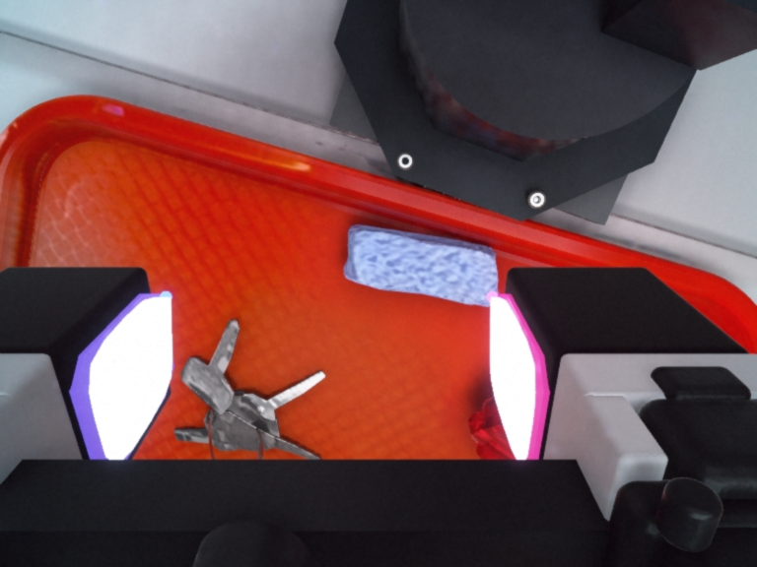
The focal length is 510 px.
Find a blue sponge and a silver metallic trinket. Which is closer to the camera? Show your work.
Blue sponge: at (383, 253), depth ≈ 24.0 cm
Silver metallic trinket: at (250, 421), depth ≈ 27.9 cm
Comparison: 24.0 < 27.9
Answer: blue sponge
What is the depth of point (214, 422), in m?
0.28
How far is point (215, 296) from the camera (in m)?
0.27
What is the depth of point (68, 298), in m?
0.08
